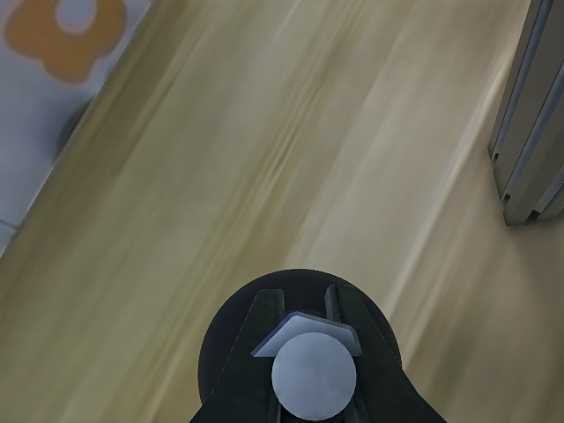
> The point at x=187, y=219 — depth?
40.4 centimeters.
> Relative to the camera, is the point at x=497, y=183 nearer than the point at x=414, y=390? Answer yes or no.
No.
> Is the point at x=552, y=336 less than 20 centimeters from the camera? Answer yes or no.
No.
